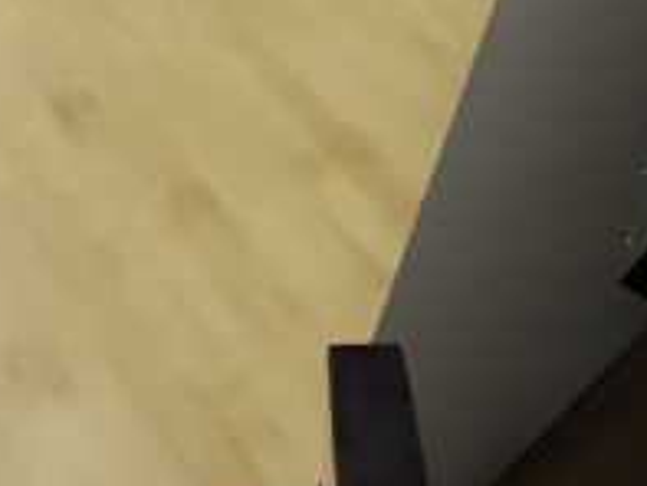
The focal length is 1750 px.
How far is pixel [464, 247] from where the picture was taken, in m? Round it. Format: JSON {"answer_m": 0.24}
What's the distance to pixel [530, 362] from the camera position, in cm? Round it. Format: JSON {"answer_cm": 17}
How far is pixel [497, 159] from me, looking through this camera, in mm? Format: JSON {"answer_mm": 245}
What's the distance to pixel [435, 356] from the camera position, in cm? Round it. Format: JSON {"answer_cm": 22}
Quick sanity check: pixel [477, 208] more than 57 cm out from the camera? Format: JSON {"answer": false}
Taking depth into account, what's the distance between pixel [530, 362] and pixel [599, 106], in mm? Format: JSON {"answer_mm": 40}
